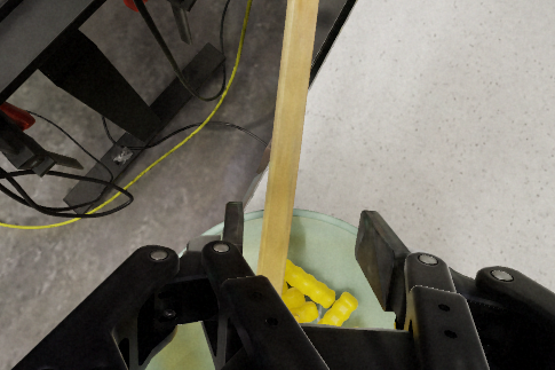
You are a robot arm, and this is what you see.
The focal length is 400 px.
Operator: fingertips to point (506, 47) under 200 mm?
[A] Yes [B] No
Robot: [B] No
Operator: Relative to my gripper, is point (542, 154) on the left or the right?
[A] right [B] left
Robot: [A] right
Operator: How far must I push the gripper forward so the fingertips line up with point (542, 154)?
[A] 38 mm [B] 78 mm [C] 325 mm [D] 159 mm
Robot: [D] 159 mm
